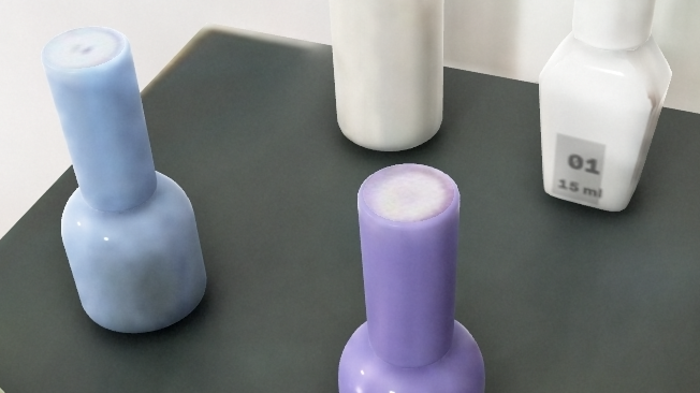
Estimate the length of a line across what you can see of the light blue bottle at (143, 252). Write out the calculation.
Actual size ≈ 2.9 cm
Endpoints: (70, 268), (199, 241)
Size in pixels = √((199 − 70)² + (268 − 241)²) = 132 px
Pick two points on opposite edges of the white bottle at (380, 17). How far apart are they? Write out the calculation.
Actual size ≈ 3.0 cm
Endpoints: (330, 19), (443, 16)
Size in pixels = √((443 − 330)² + (19 − 16)²) = 113 px
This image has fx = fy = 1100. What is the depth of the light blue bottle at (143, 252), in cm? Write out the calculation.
Depth = focal length × actual size / size in pixels = 1100 × 2.9 / 132 = 24.2 cm
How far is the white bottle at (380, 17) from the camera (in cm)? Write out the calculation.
Depth = focal length × actual size / size in pixels = 1100 × 3.0 / 113 = 29.2 cm
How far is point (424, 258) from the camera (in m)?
0.188
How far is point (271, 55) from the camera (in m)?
0.349
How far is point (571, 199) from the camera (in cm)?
29.3
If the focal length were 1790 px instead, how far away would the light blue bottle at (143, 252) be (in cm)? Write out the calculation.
Depth = focal length × actual size / size in pixels = 1790 × 2.9 / 132 = 39.3 cm
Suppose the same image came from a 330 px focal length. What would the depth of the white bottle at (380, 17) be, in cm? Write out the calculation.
Depth = focal length × actual size / size in pixels = 330 × 3.0 / 113 = 8.8 cm
